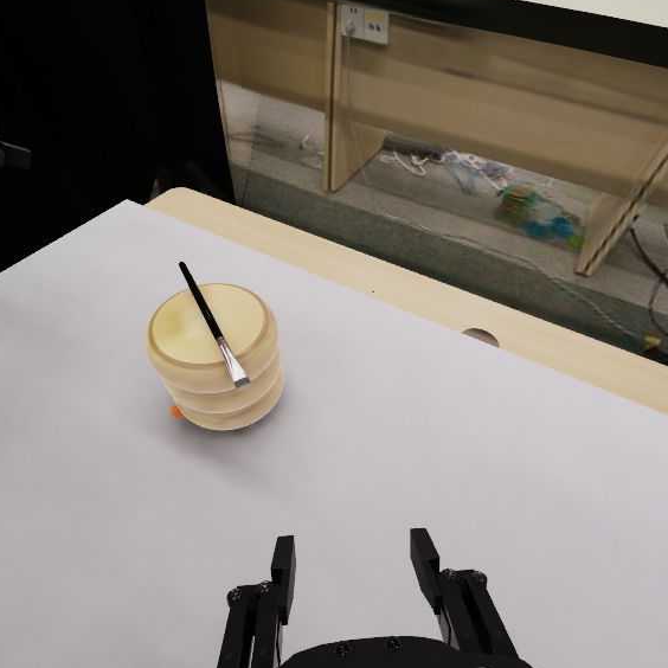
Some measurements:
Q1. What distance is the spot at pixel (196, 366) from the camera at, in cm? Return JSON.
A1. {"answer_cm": 27.1}

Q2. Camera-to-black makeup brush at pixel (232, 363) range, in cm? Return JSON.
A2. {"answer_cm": 26.7}

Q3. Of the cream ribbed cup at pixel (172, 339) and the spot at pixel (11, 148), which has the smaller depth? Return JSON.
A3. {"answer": "cream ribbed cup at pixel (172, 339)"}

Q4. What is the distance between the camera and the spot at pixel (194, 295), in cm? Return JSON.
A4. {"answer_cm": 31.1}

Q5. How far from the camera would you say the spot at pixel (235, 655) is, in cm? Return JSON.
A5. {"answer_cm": 10.5}

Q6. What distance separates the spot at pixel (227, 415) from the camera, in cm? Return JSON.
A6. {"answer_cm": 32.0}

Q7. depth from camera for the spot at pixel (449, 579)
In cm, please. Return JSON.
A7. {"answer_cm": 13.0}

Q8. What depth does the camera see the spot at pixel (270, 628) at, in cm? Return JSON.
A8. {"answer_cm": 11.4}

